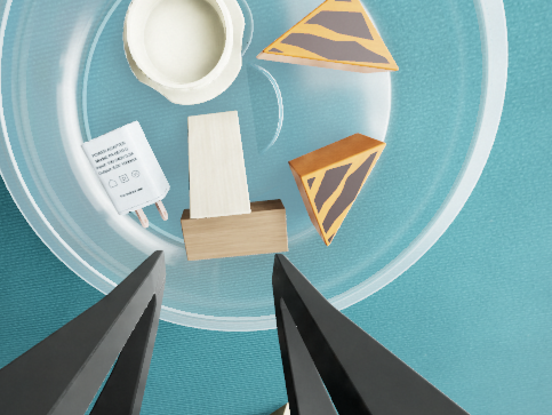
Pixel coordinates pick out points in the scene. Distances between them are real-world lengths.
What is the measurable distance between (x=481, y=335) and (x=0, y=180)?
0.341m

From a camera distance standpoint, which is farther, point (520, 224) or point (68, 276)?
point (520, 224)

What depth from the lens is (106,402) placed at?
7.5 cm

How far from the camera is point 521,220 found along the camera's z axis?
20.9 cm

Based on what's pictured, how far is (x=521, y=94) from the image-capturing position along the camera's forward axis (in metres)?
0.172

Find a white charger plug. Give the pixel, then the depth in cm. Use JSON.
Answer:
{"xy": [116, 164], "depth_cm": 11.9}

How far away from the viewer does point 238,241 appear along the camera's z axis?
15.9 cm

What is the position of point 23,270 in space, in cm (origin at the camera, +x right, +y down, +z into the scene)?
(-17.8, 4.3, 16.0)

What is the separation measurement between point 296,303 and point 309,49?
0.096m

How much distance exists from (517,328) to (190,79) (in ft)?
0.908

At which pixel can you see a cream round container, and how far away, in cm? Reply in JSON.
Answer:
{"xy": [188, 69], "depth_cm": 11.8}

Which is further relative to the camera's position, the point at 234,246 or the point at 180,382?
the point at 180,382

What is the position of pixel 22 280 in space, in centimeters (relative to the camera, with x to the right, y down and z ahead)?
(-18.1, 5.1, 16.3)

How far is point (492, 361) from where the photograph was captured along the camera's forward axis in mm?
262

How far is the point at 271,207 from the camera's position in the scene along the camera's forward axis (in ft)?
0.514

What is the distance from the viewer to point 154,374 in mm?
219

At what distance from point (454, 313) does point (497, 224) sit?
2.73 inches

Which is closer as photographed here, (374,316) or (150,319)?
(150,319)

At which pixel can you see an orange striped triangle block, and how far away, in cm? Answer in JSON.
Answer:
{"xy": [342, 44], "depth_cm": 11.0}

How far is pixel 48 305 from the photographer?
0.176 m
